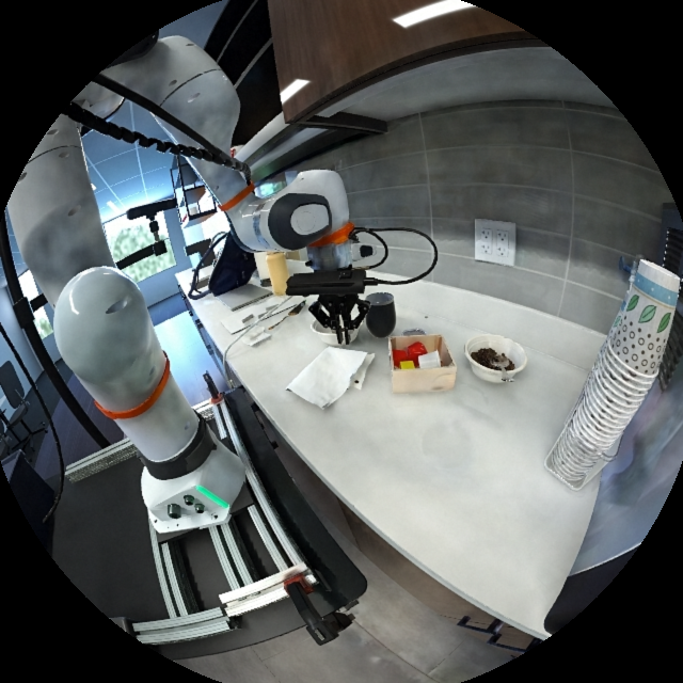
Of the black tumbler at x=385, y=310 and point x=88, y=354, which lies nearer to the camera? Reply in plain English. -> Point x=88, y=354, I think.
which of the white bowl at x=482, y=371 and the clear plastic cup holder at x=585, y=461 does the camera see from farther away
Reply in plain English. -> The white bowl is deeper.
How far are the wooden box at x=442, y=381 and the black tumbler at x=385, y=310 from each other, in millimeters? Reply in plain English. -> 252 mm
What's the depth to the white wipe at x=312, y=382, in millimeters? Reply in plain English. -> I'd say 546 mm.
